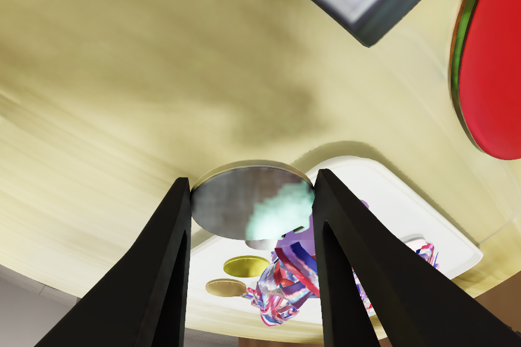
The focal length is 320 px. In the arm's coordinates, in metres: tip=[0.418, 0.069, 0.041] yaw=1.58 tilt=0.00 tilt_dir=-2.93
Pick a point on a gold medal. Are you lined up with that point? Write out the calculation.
Gold medal: at (260, 265)
Spot straight below the gripper: (245, 79)
Offset right in the picture ≈ 0.017 m
Offset up in the picture ≈ -0.170 m
Picture right, in the arm's axes = (cos(yaw), sin(yaw)) = (cos(1.58), sin(1.58)) = (-0.009, 1.000)
Picture up, in the arm's axes = (-sin(yaw), cos(yaw)) = (-1.000, -0.009)
Move = offset right · picture right + offset up · picture up = 0.017 · (-0.009, 1.000) + (-0.170) · (-1.000, -0.009) = (0.170, 0.019) m
Goal = tip + move = (0.418, 0.069) + (0.170, 0.019) = (0.588, 0.088) m
Distance to move = √(0.170² + 0.019²) = 0.171 m
Lined up (within 0.02 m)? 0.171 ≥ 0.02, so no
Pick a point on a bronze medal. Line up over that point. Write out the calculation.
Bronze medal: at (233, 284)
Spot straight below the gripper: (245, 79)
Offset right in the picture ≈ -0.004 m
Offset up in the picture ≈ -0.213 m
Picture right, in the arm's axes = (cos(yaw), sin(yaw)) = (cos(1.58), sin(1.58)) = (-0.009, 1.000)
Picture up, in the arm's axes = (-sin(yaw), cos(yaw)) = (-1.000, -0.009)
Move = offset right · picture right + offset up · picture up = -0.004 · (-0.009, 1.000) + (-0.213) · (-1.000, -0.009) = (0.213, -0.002) m
Goal = tip + move = (0.418, 0.069) + (0.213, -0.002) = (0.631, 0.067) m
Distance to move = √(0.213² + (-0.002)²) = 0.213 m
Lined up already (within 0.02 m)? 0.213 ≥ 0.02, so no
